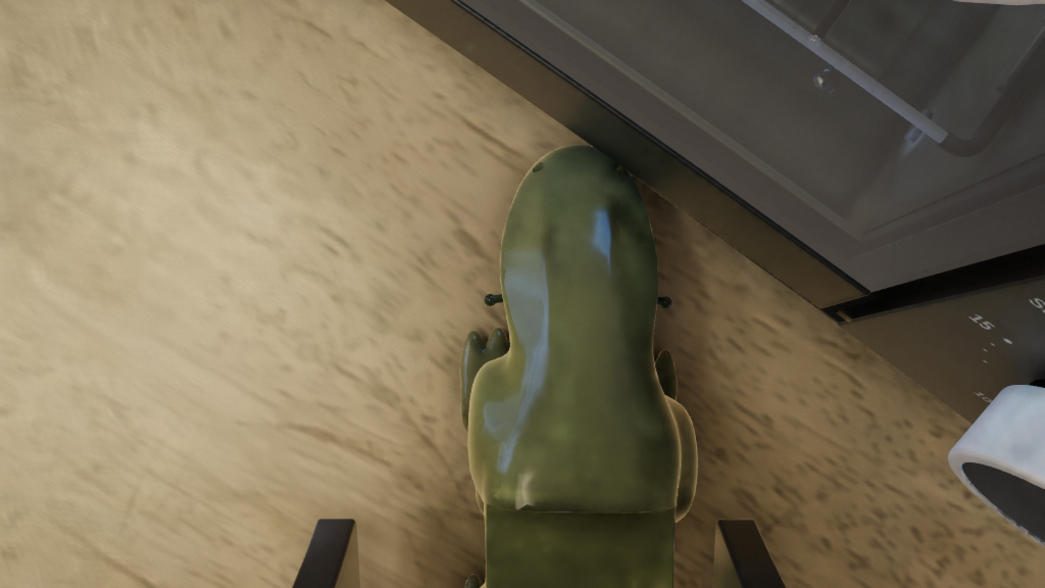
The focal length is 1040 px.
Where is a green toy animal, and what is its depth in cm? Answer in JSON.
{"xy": [579, 440], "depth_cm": 17.4}
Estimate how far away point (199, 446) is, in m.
0.230
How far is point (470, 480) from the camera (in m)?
0.230
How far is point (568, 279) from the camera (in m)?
0.183
